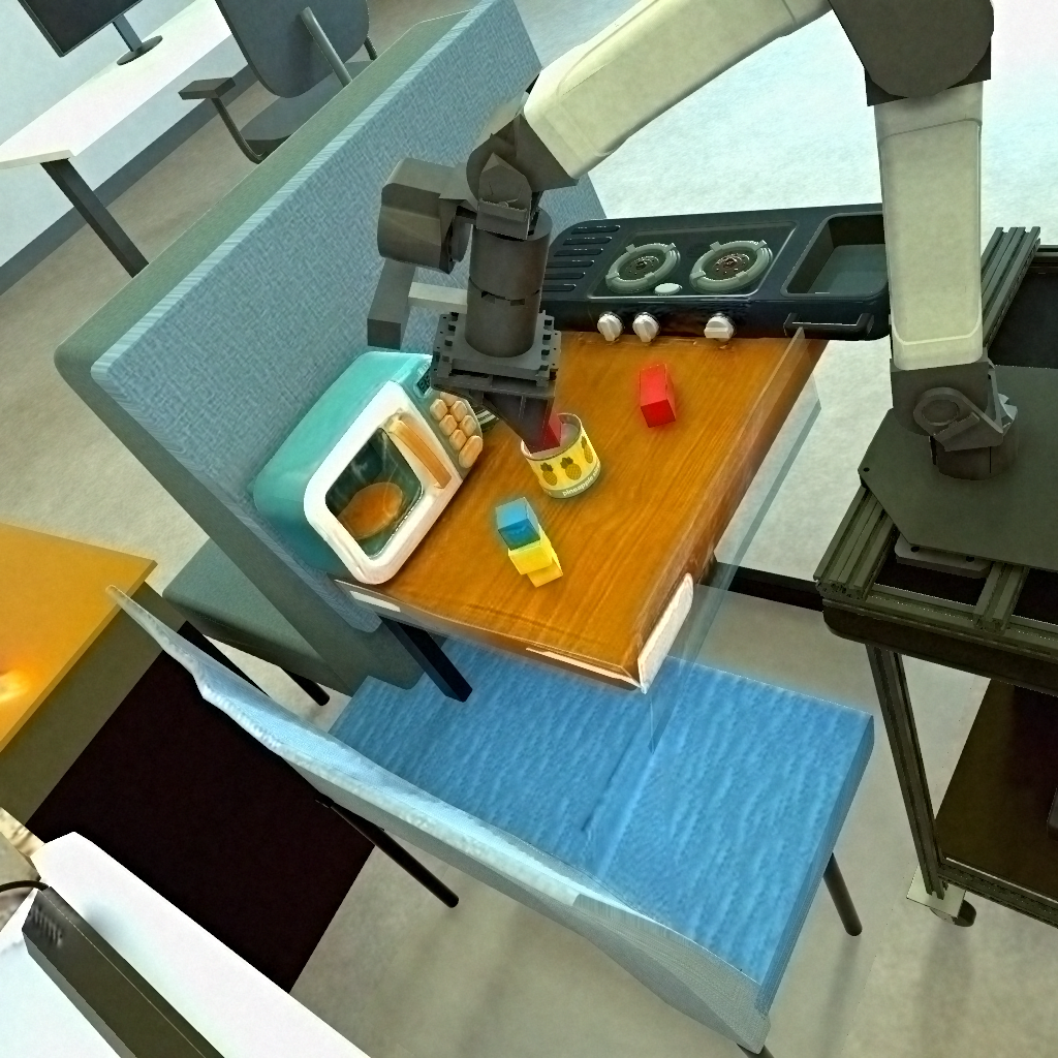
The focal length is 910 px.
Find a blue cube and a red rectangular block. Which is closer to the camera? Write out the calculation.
Blue cube: at (517, 533), depth ~ 79.4 cm
Red rectangular block: at (650, 396), depth ~ 92.3 cm
Depths: 79.4 < 92.3
Closer to the camera: blue cube
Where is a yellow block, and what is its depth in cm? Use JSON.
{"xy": [536, 557], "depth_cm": 81.0}
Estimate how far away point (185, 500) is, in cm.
104.5
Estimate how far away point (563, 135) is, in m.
0.56
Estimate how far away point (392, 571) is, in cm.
92.5
